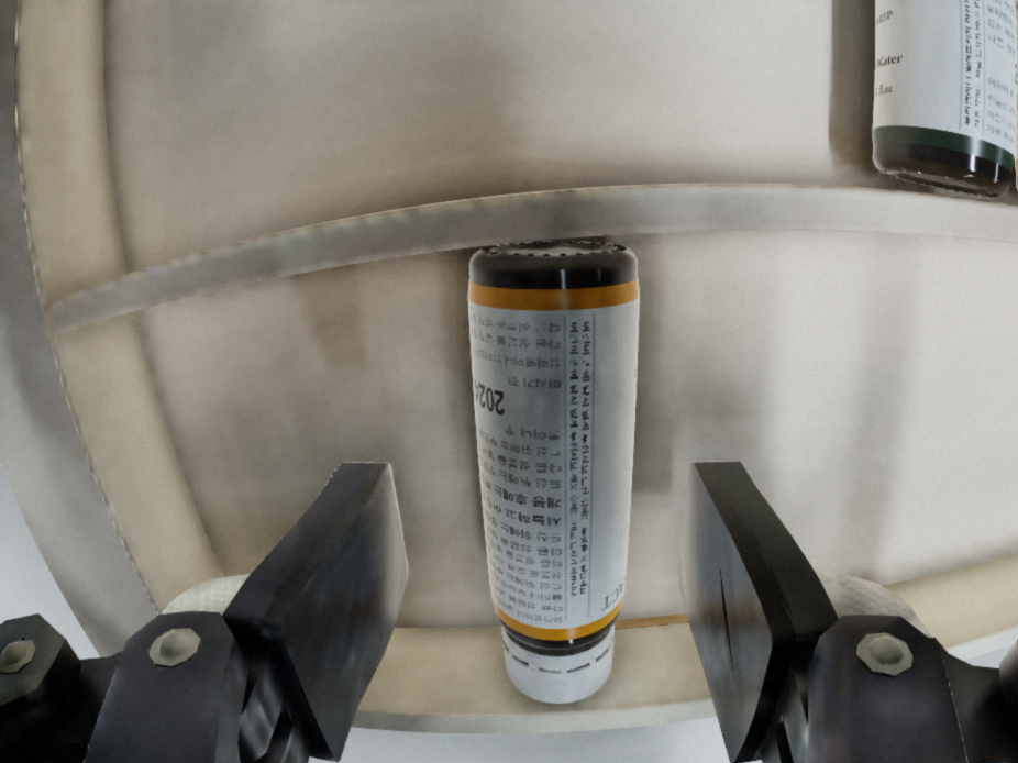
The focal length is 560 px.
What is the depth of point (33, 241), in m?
0.061
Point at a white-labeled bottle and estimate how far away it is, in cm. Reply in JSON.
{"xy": [574, 574], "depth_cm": 8.1}
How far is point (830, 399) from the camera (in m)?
0.096
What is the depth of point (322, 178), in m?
0.081
